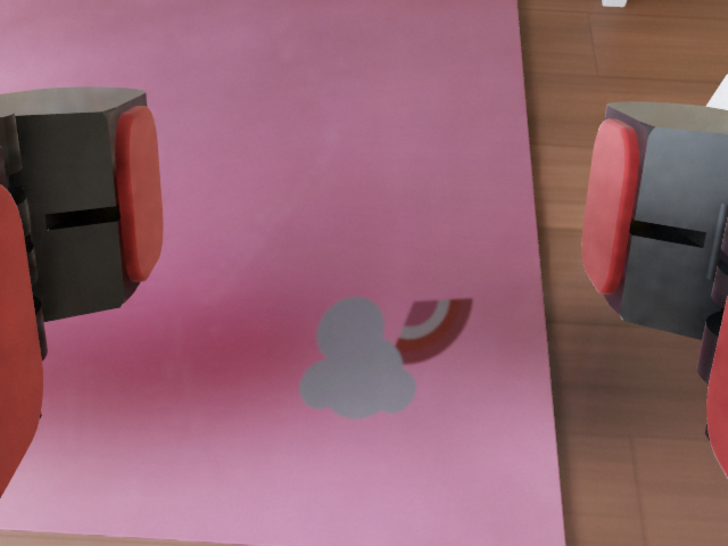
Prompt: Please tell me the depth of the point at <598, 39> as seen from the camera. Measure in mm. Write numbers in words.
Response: One thousand one hundred ninety-five millimetres

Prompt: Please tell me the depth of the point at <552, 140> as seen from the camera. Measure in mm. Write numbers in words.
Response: One thousand eighty-six millimetres

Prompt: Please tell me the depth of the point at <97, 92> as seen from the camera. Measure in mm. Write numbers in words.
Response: One hundred fifty-five millimetres

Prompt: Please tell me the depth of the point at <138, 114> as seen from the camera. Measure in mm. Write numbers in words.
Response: One hundred forty millimetres

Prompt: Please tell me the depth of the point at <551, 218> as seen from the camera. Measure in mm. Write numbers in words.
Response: One thousand fifteen millimetres

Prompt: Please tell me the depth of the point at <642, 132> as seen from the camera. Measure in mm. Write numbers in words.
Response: One hundred thirty millimetres

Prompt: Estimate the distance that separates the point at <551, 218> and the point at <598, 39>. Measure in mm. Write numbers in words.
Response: Three hundred eighty-eight millimetres

